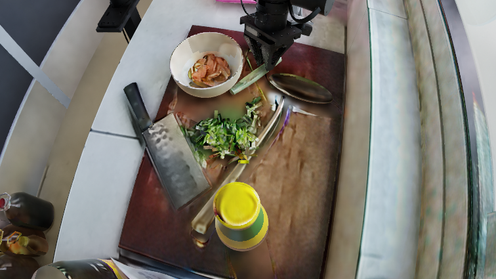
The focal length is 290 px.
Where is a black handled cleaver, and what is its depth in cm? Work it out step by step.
Location: (182, 163)
Opposite edges: (148, 149), (181, 132)
Size in the image = sqrt((181 - 148)^2 + (149 - 132)^2) = 37 px
True size ≈ 7.2 cm
Distance = focal length * true size / size in the image = 290 * 7.2 / 37 = 56.4 cm
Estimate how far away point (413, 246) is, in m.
0.338
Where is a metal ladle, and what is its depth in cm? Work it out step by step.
Location: (279, 81)
Opposite edges: (269, 77), (333, 98)
Size in the image = sqrt((333 - 269)^2 + (98 - 77)^2) = 67 px
True size ≈ 13.5 cm
Distance = focal length * true size / size in the image = 290 * 13.5 / 67 = 58.4 cm
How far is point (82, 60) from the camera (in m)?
1.473
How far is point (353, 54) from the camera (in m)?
0.554
